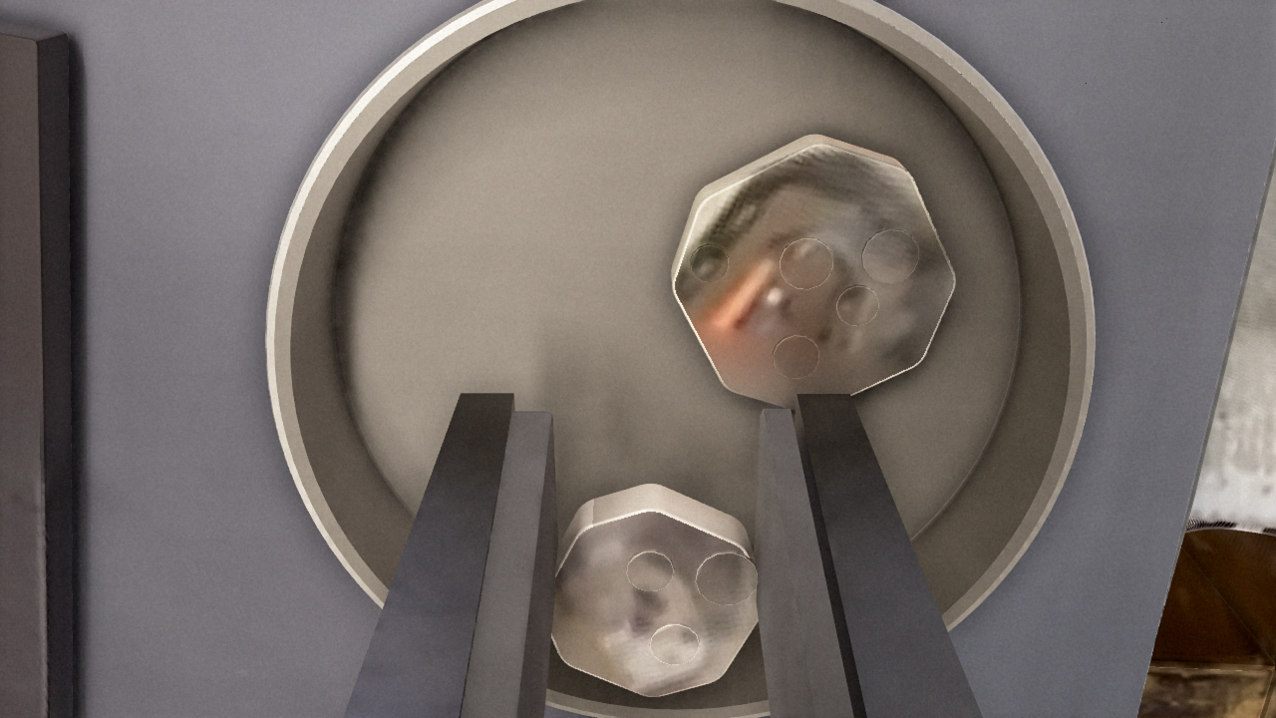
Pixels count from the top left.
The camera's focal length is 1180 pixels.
The width across the octagonal watch component at (857, 243) works out to 2 cm.
In camera coordinates, the octagonal watch component at (857, 243) has a depth of 10 cm.
